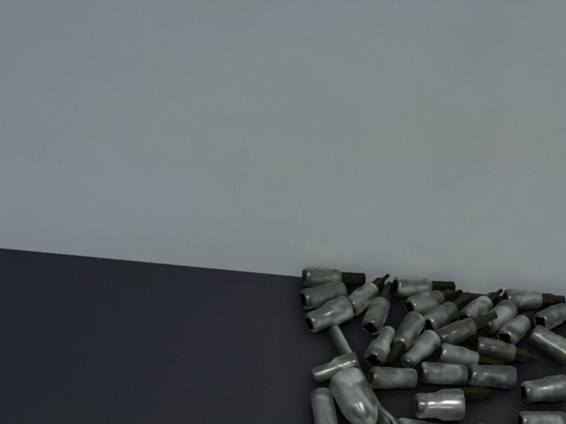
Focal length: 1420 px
Q: distance between the large silver cylinder seen at (351,405) and the surface at (530,323), in metres?
0.125
How far do you reckon the socket seen at (334,314) is from the surface at (440,300), in metres?
0.062
How far is the surface at (334,421) to the surface at (488,362), in metres?
0.096
need distance the surface at (406,283) to the surface at (442,402)
I need it in metres.
0.080
distance camera the large silver cylinder seen at (351,405)
I need it in metres.
0.696
From where this photo was taken, how far away is the surface at (530,323), in metres?
0.764
Is the surface at (488,362) more distant from the camera than 0.34 m?
Yes
